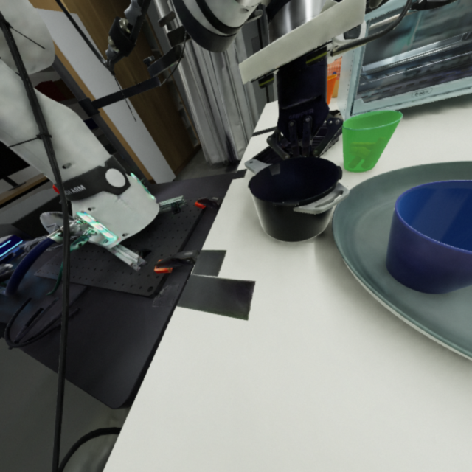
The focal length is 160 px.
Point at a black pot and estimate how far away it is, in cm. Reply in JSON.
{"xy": [290, 186], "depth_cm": 28.4}
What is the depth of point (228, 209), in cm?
35.0
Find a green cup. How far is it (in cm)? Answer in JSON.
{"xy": [381, 127], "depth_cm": 24.2}
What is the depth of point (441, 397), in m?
0.12
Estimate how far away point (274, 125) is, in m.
0.66
